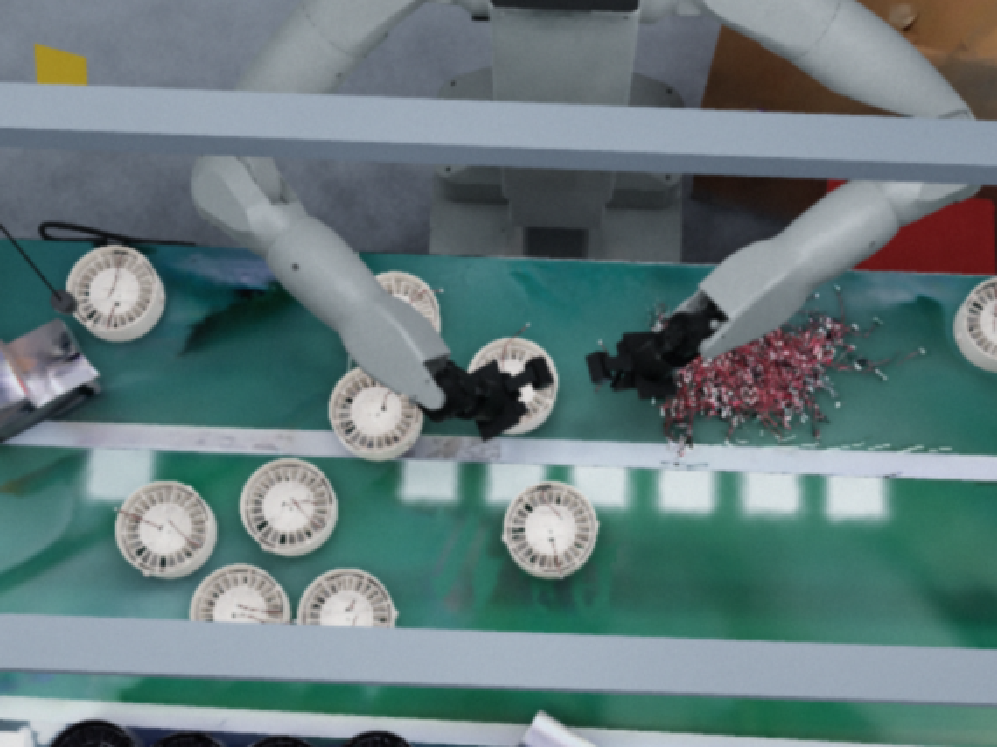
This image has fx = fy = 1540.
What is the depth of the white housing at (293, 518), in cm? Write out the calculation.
Actual span ≈ 14.9 cm
Endpoints: (266, 463), (309, 550)
Apparent span = √((309 - 266)² + (550 - 463)²) = 97 px
Distance = focal length × actual span / apparent span = 1540 × 14.9 / 97 = 236.6 cm
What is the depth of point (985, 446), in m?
2.430
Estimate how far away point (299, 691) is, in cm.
232.0
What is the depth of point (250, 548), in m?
2.375
